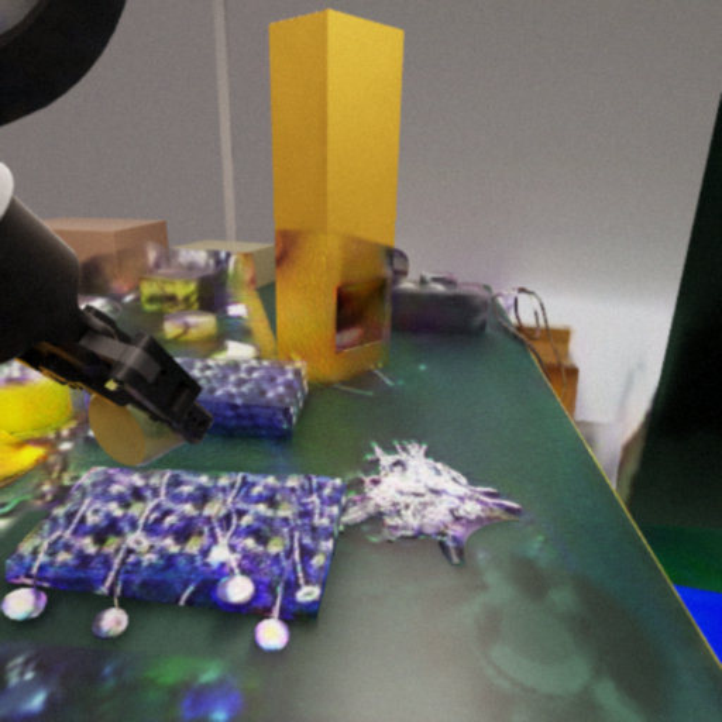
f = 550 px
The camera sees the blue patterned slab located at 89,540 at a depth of 37 cm.
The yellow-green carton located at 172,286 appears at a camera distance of 99 cm.
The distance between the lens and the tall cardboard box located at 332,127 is 59 cm.
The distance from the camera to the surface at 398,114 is 66 cm.
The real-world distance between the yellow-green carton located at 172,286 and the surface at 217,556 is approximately 72 cm.
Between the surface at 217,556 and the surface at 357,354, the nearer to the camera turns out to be the surface at 217,556.
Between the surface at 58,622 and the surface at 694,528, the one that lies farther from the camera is the surface at 694,528.
